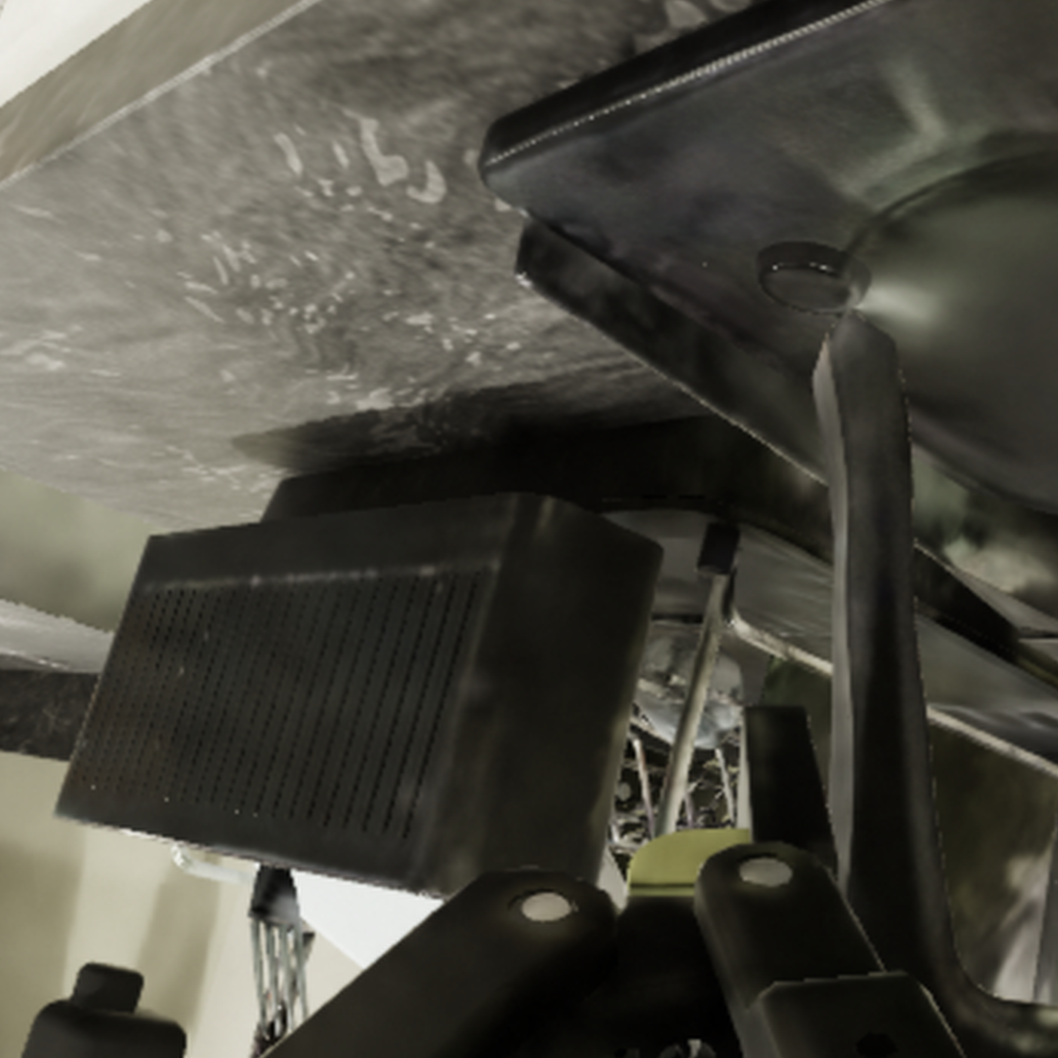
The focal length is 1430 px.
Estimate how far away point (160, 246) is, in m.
0.403
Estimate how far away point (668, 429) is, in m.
0.447
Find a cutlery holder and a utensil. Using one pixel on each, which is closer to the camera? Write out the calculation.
Cutlery holder: pixel (438, 646), depth ≈ 39.6 cm
Utensil: pixel (270, 906), depth ≈ 48.6 cm
Depths: 39.6 < 48.6
Answer: cutlery holder
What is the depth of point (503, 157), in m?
0.290
